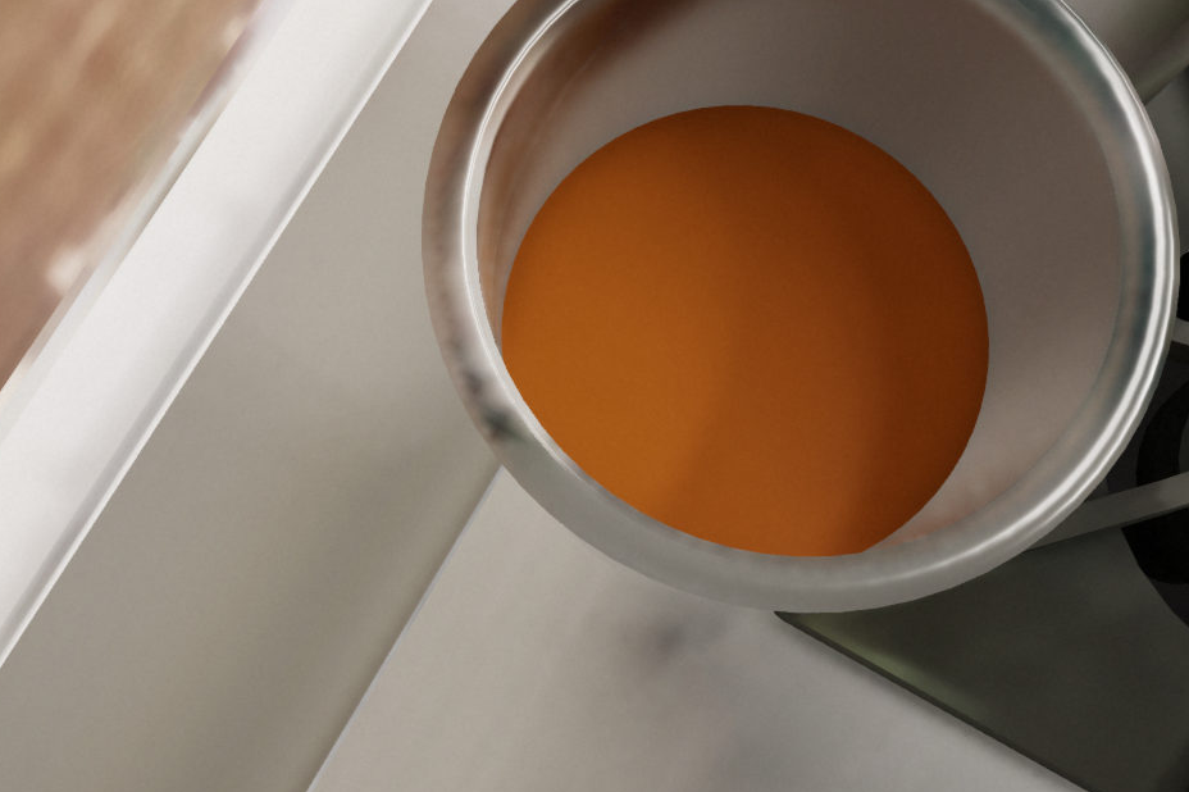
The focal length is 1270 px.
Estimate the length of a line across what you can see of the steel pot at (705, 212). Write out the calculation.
Physical size ≈ 20.0 cm
Edge pixels: (424, 285), (1179, 285)
Apparent size = 1179 - 424 = 755 px
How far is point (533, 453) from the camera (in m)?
0.329
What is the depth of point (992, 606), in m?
0.532
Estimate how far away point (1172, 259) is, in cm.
33.9
